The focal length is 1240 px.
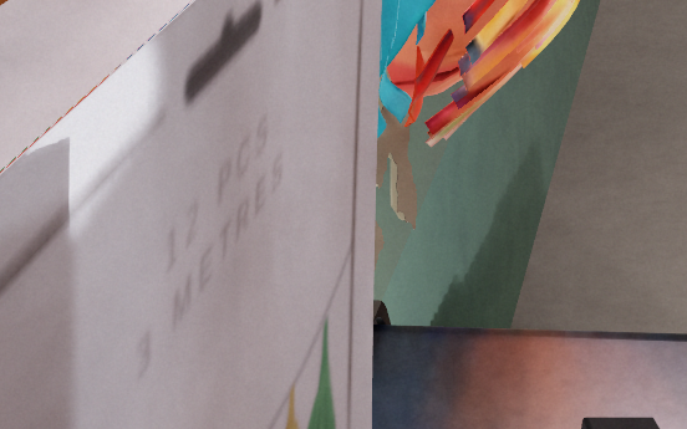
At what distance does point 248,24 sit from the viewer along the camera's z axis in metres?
0.15

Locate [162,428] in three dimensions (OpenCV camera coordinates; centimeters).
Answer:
(-2.2, 2.6, 15.1)

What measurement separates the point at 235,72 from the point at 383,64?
28.3 cm

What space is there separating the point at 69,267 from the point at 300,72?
74 millimetres

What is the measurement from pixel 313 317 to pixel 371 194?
0.103ft

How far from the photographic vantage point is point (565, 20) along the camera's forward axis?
51.7cm

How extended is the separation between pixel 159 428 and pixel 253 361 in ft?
0.12

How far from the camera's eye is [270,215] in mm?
179

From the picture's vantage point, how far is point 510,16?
0.47 meters

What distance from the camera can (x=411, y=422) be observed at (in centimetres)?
54.5

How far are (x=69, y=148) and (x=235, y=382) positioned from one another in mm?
80

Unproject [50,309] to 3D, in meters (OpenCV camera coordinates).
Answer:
(-0.026, 0.009, 0.110)

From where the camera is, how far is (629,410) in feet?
1.72

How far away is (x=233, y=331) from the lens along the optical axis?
173 mm

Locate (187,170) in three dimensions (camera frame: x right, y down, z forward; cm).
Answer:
(-1.8, -0.5, 14.0)

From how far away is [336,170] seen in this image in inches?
8.27

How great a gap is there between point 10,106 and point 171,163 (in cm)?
2.9

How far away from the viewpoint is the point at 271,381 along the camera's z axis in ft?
0.65
